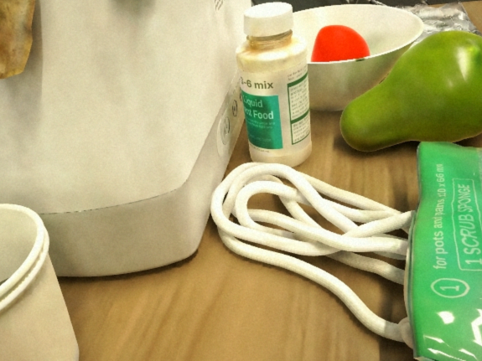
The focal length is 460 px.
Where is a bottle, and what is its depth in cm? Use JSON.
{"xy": [278, 136], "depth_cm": 27.3}
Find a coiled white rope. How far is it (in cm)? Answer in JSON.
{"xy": [396, 247], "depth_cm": 19.3}
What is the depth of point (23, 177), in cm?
19.1
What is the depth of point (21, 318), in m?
0.152
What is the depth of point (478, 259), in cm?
16.1
